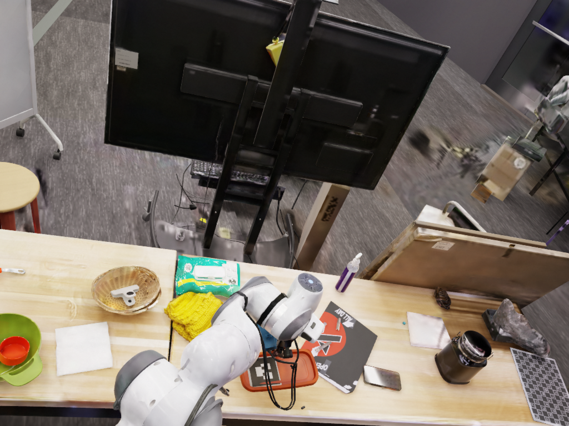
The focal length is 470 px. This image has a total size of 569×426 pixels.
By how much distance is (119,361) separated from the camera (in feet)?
4.540

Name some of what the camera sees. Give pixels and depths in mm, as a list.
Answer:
- black jar (463, 351): 1618 mm
- red measuring cup (16, 355): 1287 mm
- large brown cardboard box (447, 261): 1848 mm
- white paper napkin (71, 349): 1363 mm

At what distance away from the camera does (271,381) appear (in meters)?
1.346

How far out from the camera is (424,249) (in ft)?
5.802

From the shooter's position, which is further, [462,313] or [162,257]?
[462,313]

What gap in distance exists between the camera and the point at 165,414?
0.789 m

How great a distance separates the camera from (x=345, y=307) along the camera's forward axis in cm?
180.5

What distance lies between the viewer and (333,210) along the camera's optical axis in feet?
9.242

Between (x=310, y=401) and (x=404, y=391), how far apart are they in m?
0.355

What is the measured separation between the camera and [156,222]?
2856 millimetres

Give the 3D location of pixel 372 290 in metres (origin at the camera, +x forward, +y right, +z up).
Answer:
(1.917, 0.363, -0.319)

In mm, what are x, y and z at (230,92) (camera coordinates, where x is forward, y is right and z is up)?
(2188, -252, 568)

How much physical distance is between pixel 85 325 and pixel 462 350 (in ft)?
4.106

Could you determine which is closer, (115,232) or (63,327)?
(63,327)

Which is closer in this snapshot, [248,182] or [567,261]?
[567,261]

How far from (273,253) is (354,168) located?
0.788m

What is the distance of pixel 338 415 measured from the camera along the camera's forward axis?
4.809 feet

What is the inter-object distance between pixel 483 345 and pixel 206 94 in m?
1.571
